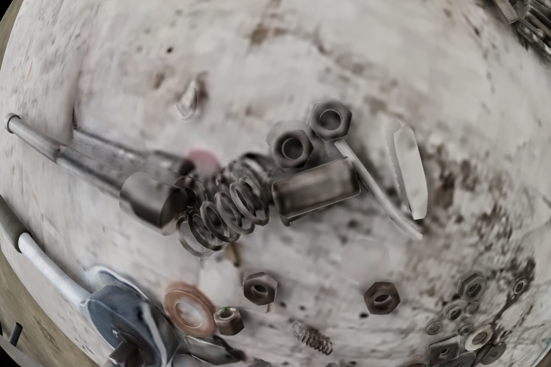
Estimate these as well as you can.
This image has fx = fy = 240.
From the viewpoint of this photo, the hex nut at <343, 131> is 8.0 centimeters away.
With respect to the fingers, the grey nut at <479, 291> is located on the right.
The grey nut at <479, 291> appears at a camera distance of 9.1 centimeters.
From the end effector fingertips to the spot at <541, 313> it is 16.3 centimeters.
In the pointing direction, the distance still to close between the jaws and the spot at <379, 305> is 1.4 centimeters.
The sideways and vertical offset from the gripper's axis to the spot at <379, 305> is 3.6 centimeters to the right and 1.9 centimeters up.
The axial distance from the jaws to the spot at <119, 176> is 1.0 centimeters.
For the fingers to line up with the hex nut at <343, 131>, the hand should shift 1.7 centimeters to the right.
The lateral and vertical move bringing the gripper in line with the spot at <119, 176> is 7.1 centimeters to the left and 7.7 centimeters up.
